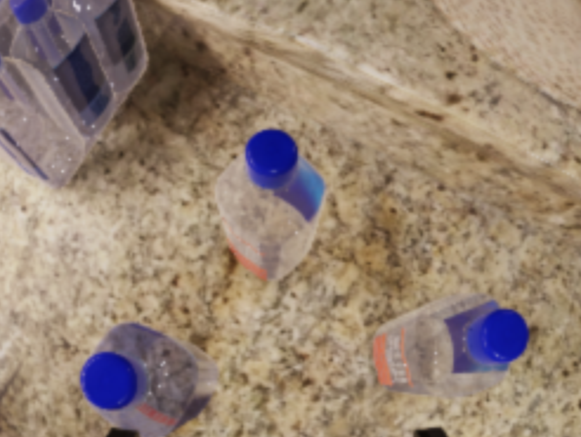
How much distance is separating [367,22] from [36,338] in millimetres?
415

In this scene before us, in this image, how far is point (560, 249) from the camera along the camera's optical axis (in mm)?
412

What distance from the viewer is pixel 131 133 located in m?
0.435

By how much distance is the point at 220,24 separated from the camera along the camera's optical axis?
0.360m

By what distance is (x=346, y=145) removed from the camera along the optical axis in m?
0.442

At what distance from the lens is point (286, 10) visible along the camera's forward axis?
0.348 metres

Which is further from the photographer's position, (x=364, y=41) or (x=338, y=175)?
(x=338, y=175)

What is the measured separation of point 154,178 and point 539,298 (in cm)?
40.2

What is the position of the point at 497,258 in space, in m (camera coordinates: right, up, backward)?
(0.204, -0.046, -0.407)

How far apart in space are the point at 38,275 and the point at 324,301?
0.270 meters

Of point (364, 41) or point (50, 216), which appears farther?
point (50, 216)

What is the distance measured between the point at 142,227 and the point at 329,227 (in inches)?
6.88

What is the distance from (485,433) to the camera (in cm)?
34.9

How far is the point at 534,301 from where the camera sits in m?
0.393

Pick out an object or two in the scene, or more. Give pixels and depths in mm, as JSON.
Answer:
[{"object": "blue capped water bottle", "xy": [275, 216], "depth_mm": 262}]

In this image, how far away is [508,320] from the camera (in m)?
0.206

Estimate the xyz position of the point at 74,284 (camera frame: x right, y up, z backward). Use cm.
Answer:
(-19.9, -6.8, -37.8)
